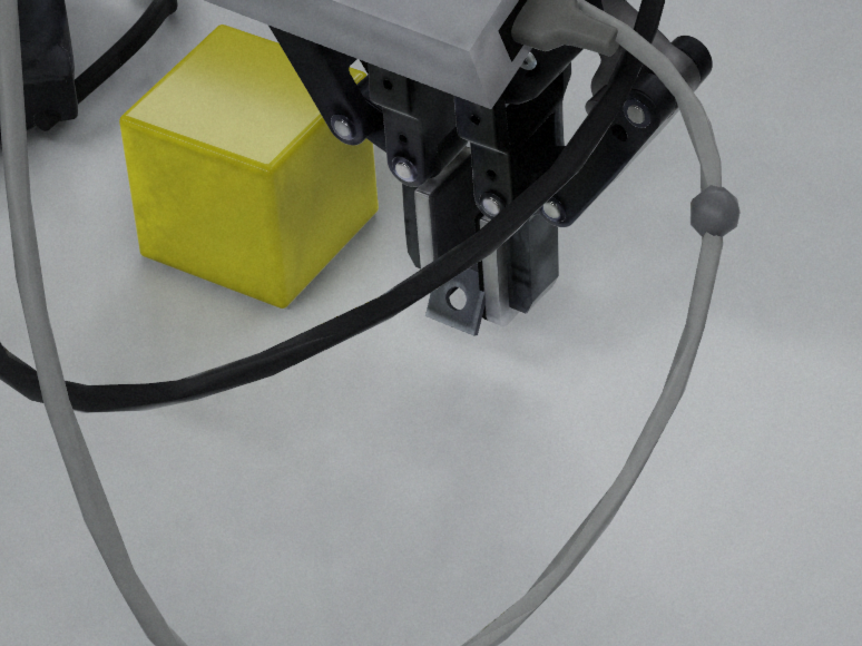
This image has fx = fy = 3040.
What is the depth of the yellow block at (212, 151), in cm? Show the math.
Physical size ≈ 6.8 cm
Opposite edges: (151, 87), (322, 268)
Apparent size = √((322 − 151)² + (268 − 87)²) = 249 px
Distance = focal length × physical size / apparent size = 3040 × 6.8 / 249 = 83.0 cm
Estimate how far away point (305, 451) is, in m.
0.794
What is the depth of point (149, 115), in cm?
81.8
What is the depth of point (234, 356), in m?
0.822
